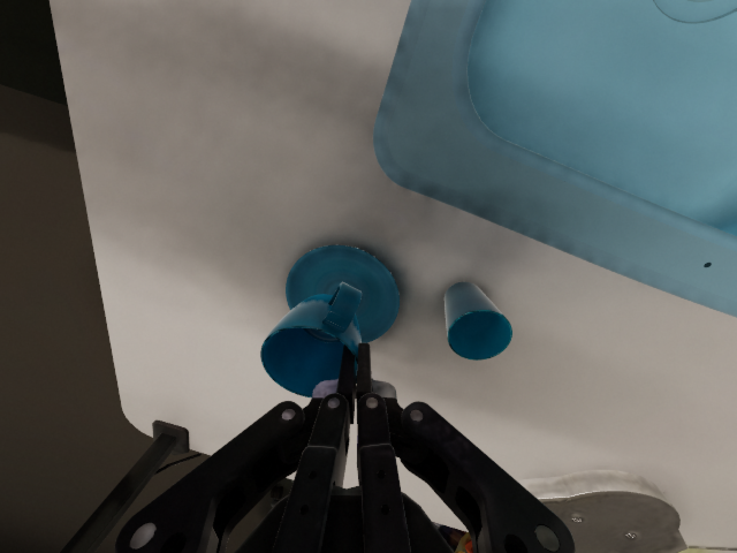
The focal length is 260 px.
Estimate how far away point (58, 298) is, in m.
1.164
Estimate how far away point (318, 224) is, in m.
0.211
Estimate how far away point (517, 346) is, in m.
0.239
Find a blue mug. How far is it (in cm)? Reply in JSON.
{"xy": [298, 351], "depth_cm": 18.1}
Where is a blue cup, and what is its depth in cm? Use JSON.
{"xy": [485, 335], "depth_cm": 19.8}
